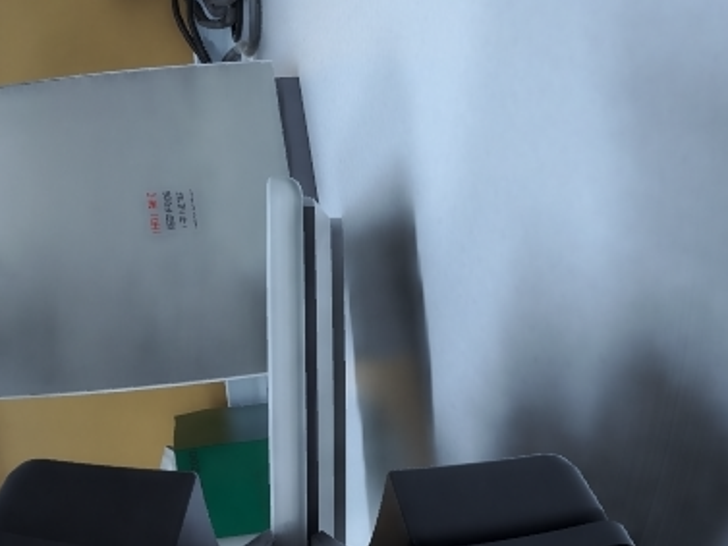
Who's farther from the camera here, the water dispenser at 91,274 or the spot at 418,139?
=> water dispenser at 91,274
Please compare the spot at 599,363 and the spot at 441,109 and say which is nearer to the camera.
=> spot at 599,363
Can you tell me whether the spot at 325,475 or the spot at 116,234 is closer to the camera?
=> spot at 325,475
